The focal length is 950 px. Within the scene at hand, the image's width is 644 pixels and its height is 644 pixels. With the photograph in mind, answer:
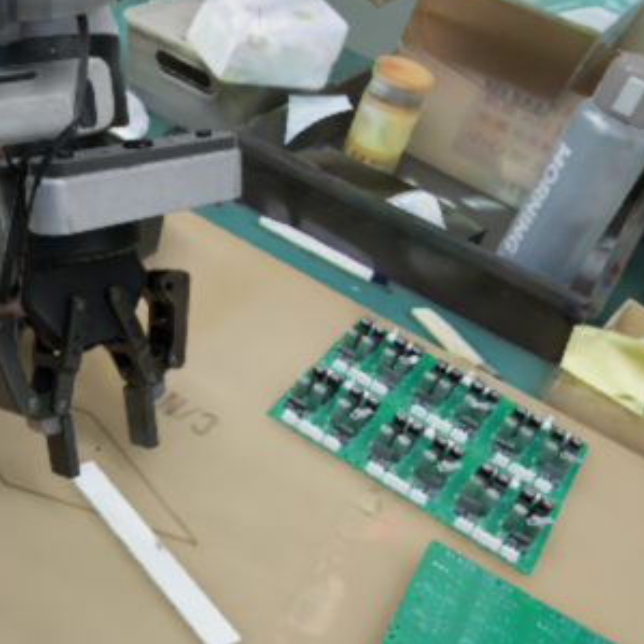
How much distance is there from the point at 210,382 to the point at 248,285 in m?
0.142

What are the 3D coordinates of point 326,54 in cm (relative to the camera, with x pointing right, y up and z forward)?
(0.1, 26.0, 95.9)

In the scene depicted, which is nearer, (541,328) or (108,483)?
(108,483)

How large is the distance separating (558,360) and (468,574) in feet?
1.101

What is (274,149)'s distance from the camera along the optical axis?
2.913ft

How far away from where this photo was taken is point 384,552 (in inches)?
24.25

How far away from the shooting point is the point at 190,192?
46.7 centimetres

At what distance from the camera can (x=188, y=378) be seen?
687 millimetres

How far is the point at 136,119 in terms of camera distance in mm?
986

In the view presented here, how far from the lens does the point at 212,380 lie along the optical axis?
2.279 feet

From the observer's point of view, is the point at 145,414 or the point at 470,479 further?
the point at 470,479

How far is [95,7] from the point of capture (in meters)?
0.413

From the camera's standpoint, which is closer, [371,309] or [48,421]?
[48,421]

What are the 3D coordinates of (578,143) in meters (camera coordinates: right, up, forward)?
(0.210, 0.148, 0.845)

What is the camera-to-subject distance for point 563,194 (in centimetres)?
86.2

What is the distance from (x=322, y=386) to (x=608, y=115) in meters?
0.343

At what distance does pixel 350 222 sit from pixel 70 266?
42.6 centimetres

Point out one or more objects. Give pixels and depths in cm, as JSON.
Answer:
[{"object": "green circuit board", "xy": [412, 431], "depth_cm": 69.7}, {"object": "white flat stick", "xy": [160, 556], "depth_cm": 54.2}]
